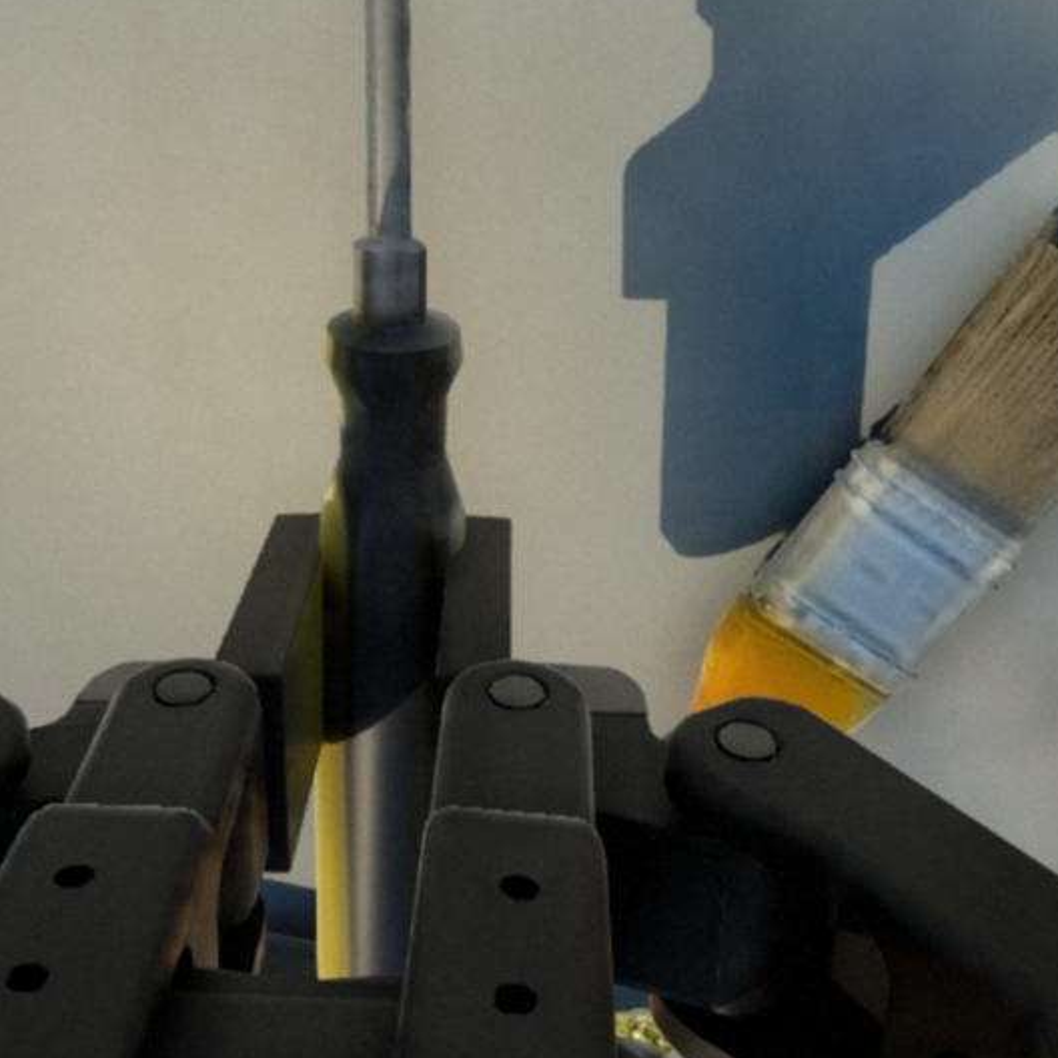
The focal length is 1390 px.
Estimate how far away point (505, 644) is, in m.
0.13
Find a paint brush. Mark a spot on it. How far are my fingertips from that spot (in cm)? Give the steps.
Where the fingertips would meet: at (395, 595), depth ≈ 16.2 cm
Paint brush: at (990, 407), depth ≈ 19.2 cm
Forward = object depth - fingertip depth = 19.2 - 16.2 = 3.0 cm
Right of the fingertips ≈ 8.1 cm
Down from the fingertips ≈ -2.0 cm
Straight-line distance = sqrt(forward^2 + right^2 + down^2) = sqrt(3.0^2 + 8.1^2 + (-2.0)^2) = 8.9 cm
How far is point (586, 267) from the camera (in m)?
0.20
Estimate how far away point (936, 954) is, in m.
0.09
